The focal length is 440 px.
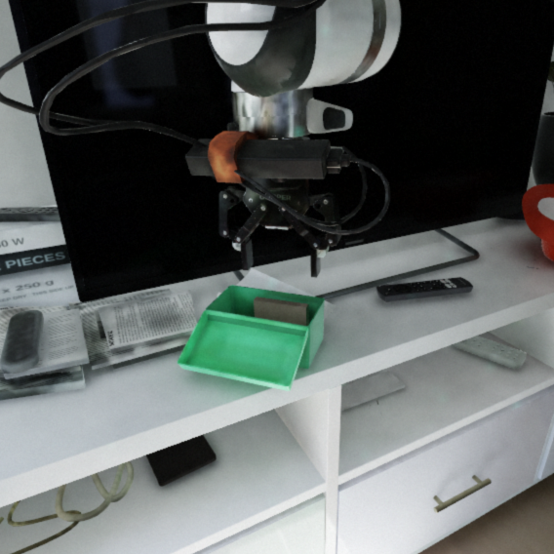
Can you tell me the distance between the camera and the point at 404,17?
71.0 centimetres

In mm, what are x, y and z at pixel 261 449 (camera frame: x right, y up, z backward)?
(-24, -272, -692)

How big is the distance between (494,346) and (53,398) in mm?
798

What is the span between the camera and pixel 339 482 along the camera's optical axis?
0.645 meters

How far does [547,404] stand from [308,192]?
684mm

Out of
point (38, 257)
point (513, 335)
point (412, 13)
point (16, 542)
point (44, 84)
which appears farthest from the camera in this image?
point (513, 335)

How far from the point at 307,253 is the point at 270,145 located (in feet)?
1.231

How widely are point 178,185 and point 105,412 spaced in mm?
323

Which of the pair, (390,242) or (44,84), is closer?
(44,84)

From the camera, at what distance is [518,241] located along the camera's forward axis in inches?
36.53

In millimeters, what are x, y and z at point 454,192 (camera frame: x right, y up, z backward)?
(361, 172, -889)

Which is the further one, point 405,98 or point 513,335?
point 513,335

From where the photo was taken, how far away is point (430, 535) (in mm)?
828

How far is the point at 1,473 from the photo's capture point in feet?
1.370

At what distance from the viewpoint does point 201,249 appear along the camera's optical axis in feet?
2.263

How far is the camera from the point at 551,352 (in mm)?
846

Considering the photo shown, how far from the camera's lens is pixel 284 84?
33.2cm
